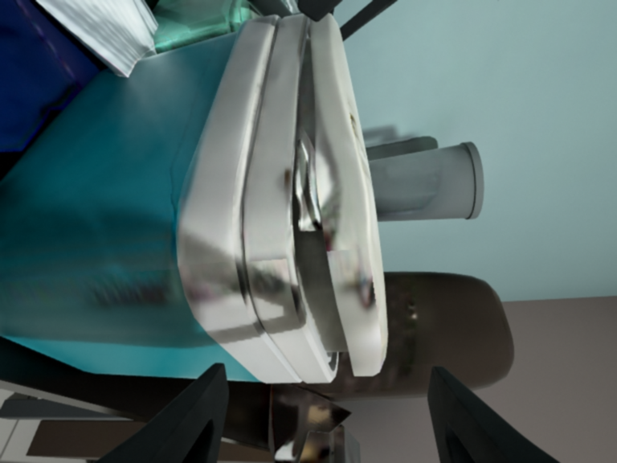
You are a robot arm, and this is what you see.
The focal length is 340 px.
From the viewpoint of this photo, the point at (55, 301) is 150 mm away.
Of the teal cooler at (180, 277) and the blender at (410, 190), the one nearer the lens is the teal cooler.
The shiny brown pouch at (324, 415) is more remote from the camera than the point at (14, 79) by 434 mm.
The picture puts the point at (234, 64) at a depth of 200 mm.
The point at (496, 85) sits 626 mm from the camera.
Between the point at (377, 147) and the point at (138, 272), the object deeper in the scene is the point at (377, 147).
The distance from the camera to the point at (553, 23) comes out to 539 mm.
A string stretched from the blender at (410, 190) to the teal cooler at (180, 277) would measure 545 mm.
